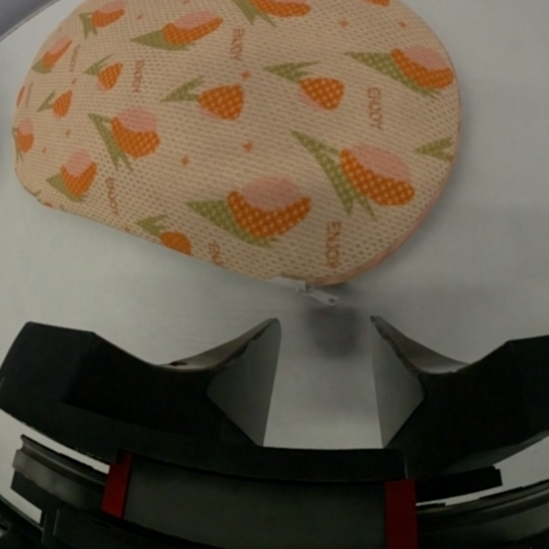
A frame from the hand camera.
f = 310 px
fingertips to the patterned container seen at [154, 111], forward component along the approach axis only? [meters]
0.050 m
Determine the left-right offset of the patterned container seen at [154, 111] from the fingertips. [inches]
3.2 in to the left
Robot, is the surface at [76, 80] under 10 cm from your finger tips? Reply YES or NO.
NO
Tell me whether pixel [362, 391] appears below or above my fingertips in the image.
below
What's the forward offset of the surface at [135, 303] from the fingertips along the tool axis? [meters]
0.020 m
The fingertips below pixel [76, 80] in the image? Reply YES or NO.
YES
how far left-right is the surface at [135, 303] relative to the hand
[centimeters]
12.2 cm to the left
